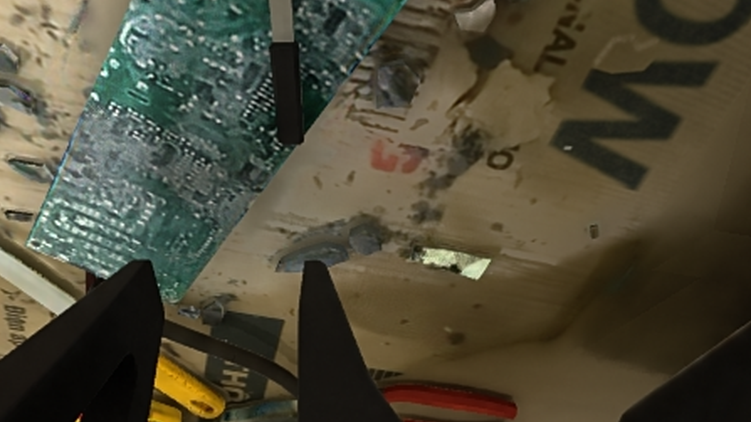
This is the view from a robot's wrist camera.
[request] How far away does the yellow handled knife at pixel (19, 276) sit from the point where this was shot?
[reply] The estimated depth of the yellow handled knife at pixel (19, 276) from the camera is 29.1 cm.
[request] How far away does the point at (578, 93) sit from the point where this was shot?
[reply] The estimated depth of the point at (578, 93) from the camera is 22.2 cm.
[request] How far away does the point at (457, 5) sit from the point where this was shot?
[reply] The estimated depth of the point at (457, 5) from the camera is 20.1 cm.
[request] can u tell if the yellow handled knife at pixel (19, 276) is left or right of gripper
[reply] Horizontally, the yellow handled knife at pixel (19, 276) is offset from the gripper to the left.
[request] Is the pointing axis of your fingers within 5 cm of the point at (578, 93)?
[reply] no
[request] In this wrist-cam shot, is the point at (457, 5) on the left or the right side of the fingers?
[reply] The point at (457, 5) is positioned to the gripper's right.
